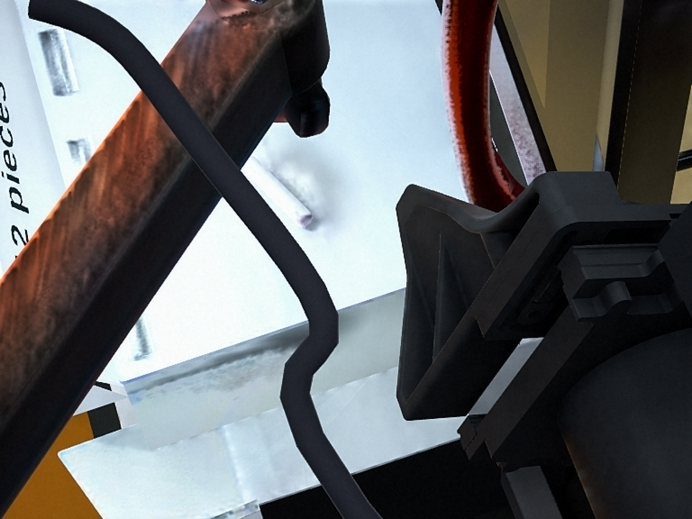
In this picture, how far from the camera is pixel (127, 143)? Answer: Roughly 13.2 inches
In this picture, how far from the camera is pixel (627, 260)? Answer: Roughly 15.0 inches
In this picture, how far from the camera is pixel (438, 404)? Answer: Roughly 17.5 inches
In this picture, how far from the camera is pixel (449, 487)? Answer: Roughly 50.7 inches
In this picture, how far from the camera is pixel (386, 84)? Answer: Roughly 40.5 inches
In this picture, how far from the camera is pixel (252, 318)? Answer: Roughly 37.2 inches
